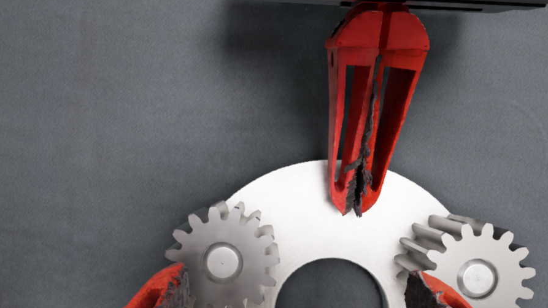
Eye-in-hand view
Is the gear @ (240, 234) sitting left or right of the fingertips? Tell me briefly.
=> My answer: left.
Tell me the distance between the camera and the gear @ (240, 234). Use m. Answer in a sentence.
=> The depth is 0.123 m.
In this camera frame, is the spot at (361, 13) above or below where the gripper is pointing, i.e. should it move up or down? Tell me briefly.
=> Up, as the camera sees it.
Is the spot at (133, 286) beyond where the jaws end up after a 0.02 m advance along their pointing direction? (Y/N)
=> Y.
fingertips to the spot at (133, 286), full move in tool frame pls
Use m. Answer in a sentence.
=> It's 0.071 m left, 0.042 m down and 0.044 m forward in the gripper's frame.
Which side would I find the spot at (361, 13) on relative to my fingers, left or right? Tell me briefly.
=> Right, judging by the image.
